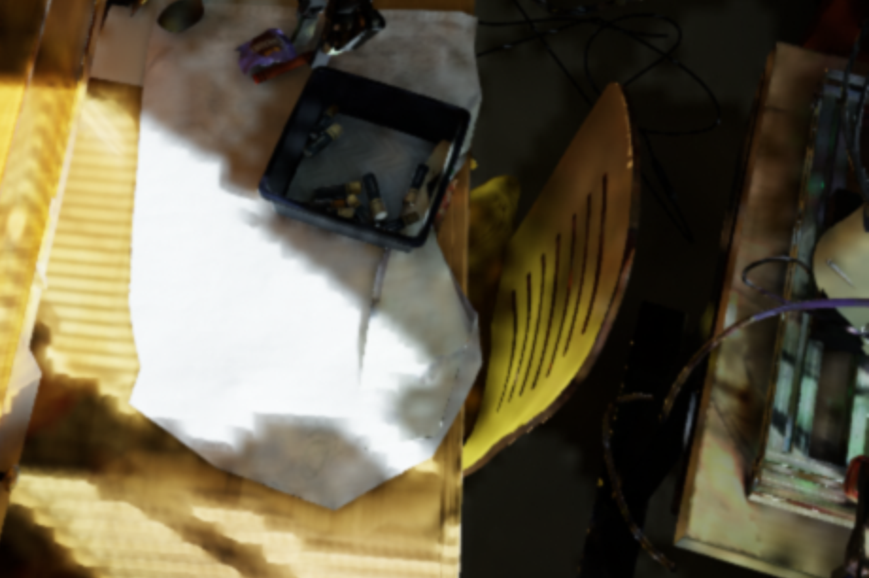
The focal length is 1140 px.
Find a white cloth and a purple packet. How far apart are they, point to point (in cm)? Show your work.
White cloth: at (220, 333), depth ≈ 108.0 cm
Purple packet: at (265, 46), depth ≈ 122.4 cm
Offset across the image ≈ 30.8 cm
Depth offset = 122.4 - 108.0 = 14.4 cm
Total distance = sqrt(offset across the image^2 + depth offset^2) = sqrt(30.8^2 + 14.4^2) = 34.0 cm
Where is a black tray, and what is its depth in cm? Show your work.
Pixel: (384, 116)
Opposite edges: (281, 131), (447, 186)
Apparent size = sqrt((447 - 281)^2 + (186 - 131)^2) = 175 px
Actual size ≈ 17.4 cm
Depth = focal length * actual size / apparent size = 1140 * 17.4 / 175 = 113.3 cm
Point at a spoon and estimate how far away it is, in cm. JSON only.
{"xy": [174, 14], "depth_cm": 124.9}
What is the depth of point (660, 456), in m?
1.524
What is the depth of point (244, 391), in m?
1.040
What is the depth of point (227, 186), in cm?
115.9
